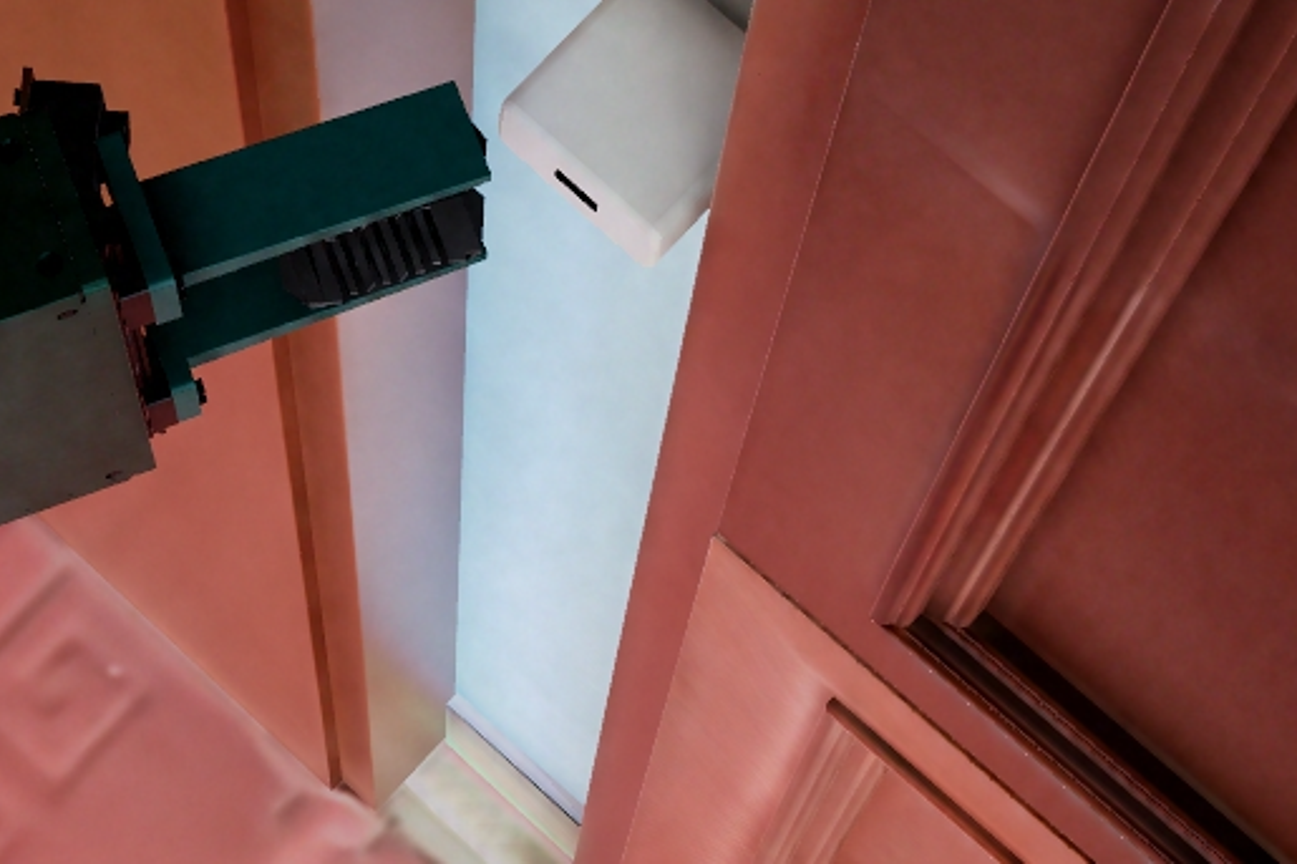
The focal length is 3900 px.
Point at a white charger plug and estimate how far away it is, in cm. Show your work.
Pixel: (666, 74)
Edge pixels: (564, 198), (732, 20)
Apparent size = sqrt((732 - 564)**2 + (198 - 20)**2) = 245 px
Actual size ~ 5.7 cm
Distance from the camera = focal length * actual size / apparent size = 3900 * 5.7 / 245 = 90.7 cm
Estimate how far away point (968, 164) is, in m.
0.660
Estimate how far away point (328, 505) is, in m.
1.458
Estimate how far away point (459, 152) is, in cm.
87.6
